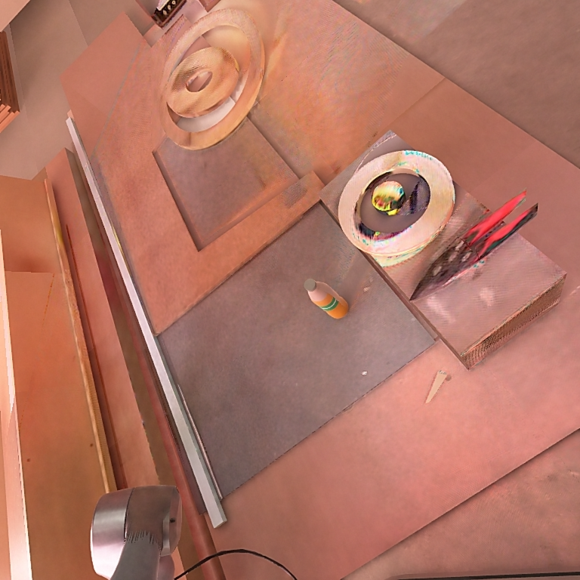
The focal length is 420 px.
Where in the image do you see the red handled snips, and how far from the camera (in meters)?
(448, 264), 0.819 meters

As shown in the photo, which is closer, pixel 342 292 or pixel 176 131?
pixel 342 292

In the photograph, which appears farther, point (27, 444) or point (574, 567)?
point (27, 444)

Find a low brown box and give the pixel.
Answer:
(485,318)

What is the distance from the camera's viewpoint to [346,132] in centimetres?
131.2

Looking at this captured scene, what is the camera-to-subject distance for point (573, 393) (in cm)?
82.3

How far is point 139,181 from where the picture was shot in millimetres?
1692

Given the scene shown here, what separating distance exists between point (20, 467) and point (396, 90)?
150.4cm

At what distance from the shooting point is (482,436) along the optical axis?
2.852 feet

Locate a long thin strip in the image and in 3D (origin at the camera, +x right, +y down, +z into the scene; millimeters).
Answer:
[211,498], at (-202, 538, 1074)

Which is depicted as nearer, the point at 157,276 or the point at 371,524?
the point at 371,524

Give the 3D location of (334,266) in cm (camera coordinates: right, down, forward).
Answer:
(12.5, -6.4, 115.8)

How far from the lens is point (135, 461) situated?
3.786ft

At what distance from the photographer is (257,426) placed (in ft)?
3.62

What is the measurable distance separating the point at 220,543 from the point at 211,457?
0.675ft

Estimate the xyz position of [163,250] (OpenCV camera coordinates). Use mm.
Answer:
(-452, -142, 1485)

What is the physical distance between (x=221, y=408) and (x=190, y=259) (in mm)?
517

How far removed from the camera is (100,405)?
1.29 m

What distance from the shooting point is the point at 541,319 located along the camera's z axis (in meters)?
0.89

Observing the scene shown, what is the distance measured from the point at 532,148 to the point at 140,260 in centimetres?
127.6

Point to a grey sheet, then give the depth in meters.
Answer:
[245, 349], 1.202 meters
